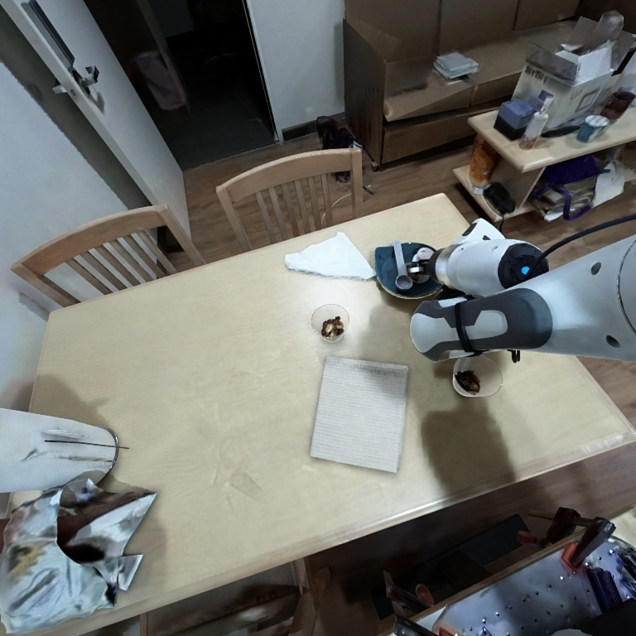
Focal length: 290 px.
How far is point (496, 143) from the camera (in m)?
1.491
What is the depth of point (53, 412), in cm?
70.2
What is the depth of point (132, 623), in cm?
93.0
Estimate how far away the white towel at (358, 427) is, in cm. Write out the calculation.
Actual span ≈ 21.5 cm
Edges: (353, 464), (370, 361)
Span in the image = √((370 − 353)² + (464 − 361)²) = 104 px
Depth = focal length × actual span ÷ span in the image = 290 × 21.5 ÷ 104 = 60.0 cm
